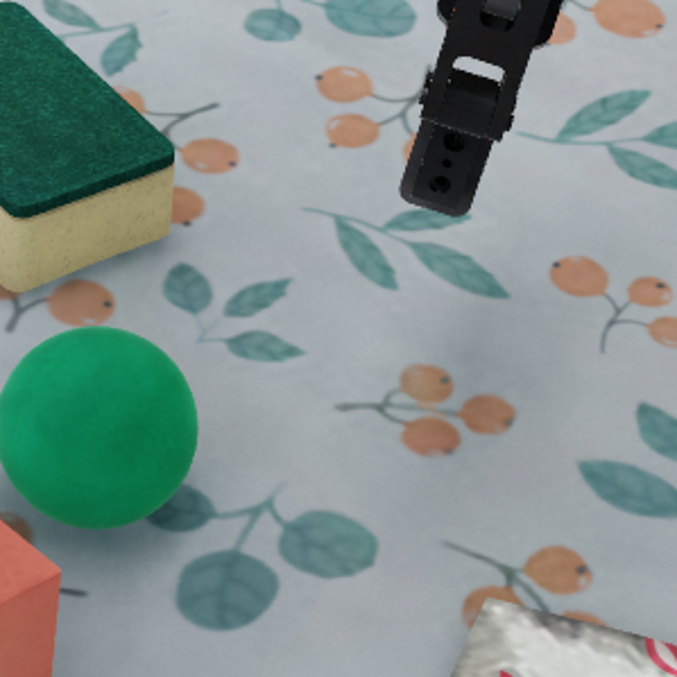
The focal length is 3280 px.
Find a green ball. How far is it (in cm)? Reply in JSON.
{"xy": [62, 444], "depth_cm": 98.1}
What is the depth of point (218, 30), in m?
1.23
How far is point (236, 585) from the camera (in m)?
1.01
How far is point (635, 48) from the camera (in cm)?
123.2
